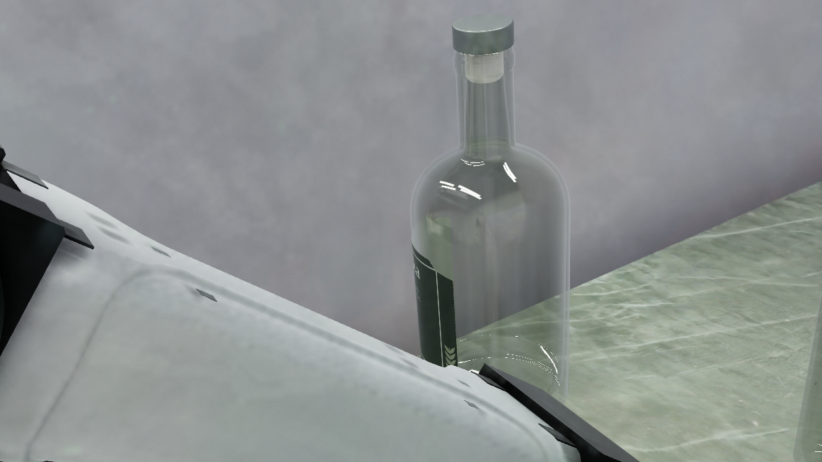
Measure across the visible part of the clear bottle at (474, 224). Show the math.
Actual size ~ 8.8 cm
Edge pixels: (410, 224), (570, 224)
Apparent size = 570 - 410 = 160 px
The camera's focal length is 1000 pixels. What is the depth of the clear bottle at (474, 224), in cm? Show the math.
Distance = focal length * actual size / apparent size = 1000 * 8.8 / 160 = 55.0 cm
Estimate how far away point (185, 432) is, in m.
0.249
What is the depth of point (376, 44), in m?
0.605
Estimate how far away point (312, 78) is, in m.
0.593
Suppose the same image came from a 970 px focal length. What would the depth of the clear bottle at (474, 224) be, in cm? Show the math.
Distance = focal length * actual size / apparent size = 970 * 8.8 / 160 = 53.4 cm
